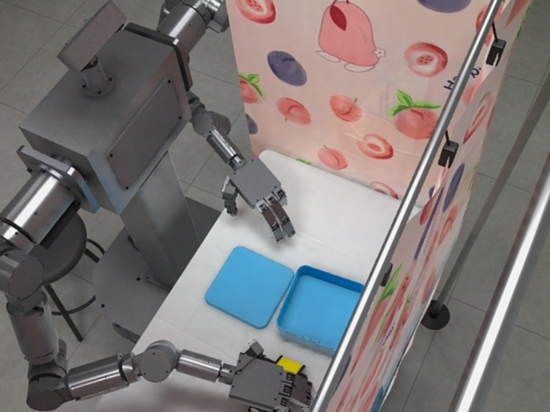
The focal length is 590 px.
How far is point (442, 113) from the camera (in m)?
0.495
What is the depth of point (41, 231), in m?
1.156
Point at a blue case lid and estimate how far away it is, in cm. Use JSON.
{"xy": [261, 284], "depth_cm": 155.1}
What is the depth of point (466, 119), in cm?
59.8
